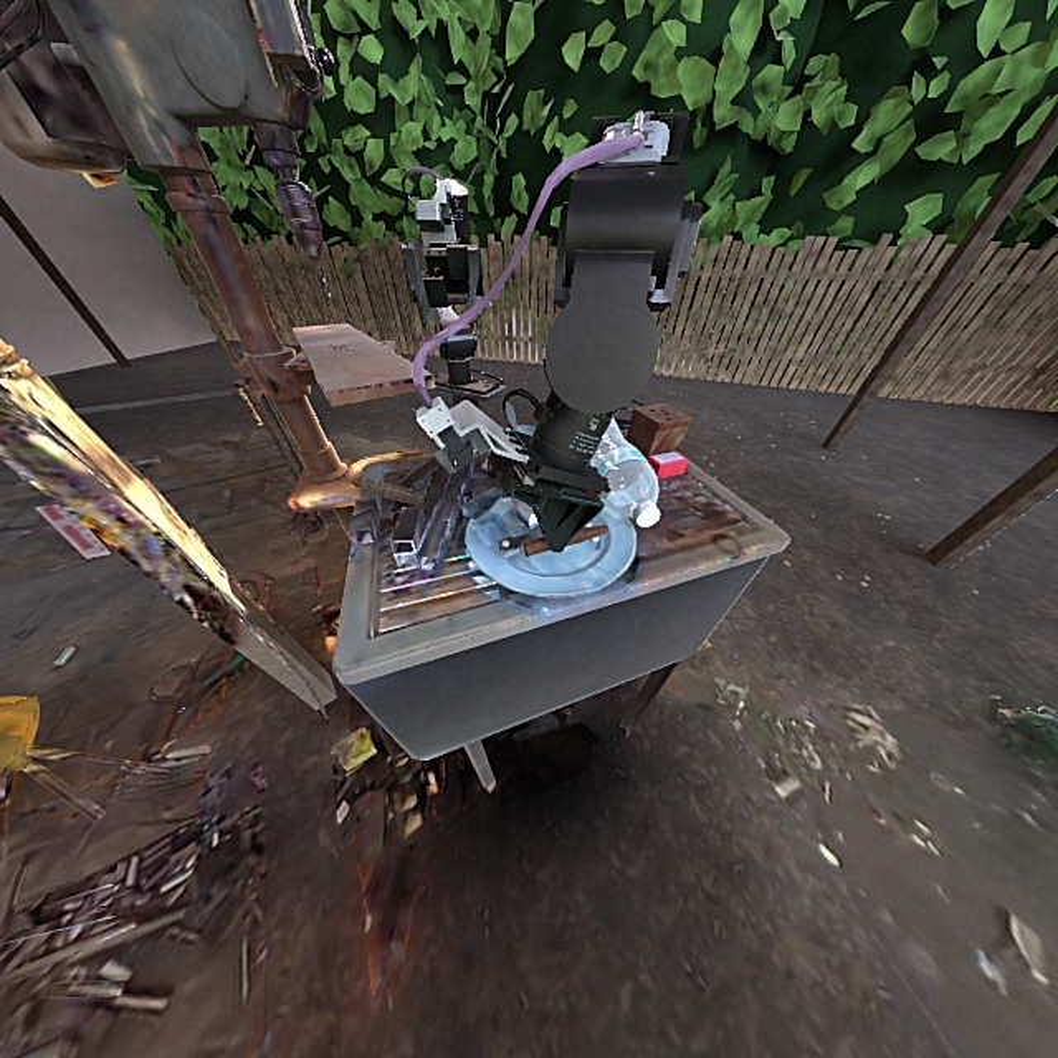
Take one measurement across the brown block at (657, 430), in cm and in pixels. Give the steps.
Real size: about 9.3 cm
Edges: (630, 420), (682, 440)
Size in pixels = sqrt((682 - 630)^2 + (440 - 420)^2) = 56 px
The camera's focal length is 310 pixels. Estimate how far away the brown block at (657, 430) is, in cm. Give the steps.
Depth = focal length * real size / size in pixels = 310 * 9.3 / 56 = 51.5 cm
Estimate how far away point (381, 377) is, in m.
0.41
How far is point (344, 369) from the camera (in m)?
0.45
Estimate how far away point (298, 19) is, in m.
0.39
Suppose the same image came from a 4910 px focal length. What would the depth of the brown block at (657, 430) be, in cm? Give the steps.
Depth = focal length * real size / size in pixels = 4910 * 9.3 / 56 = 815.4 cm
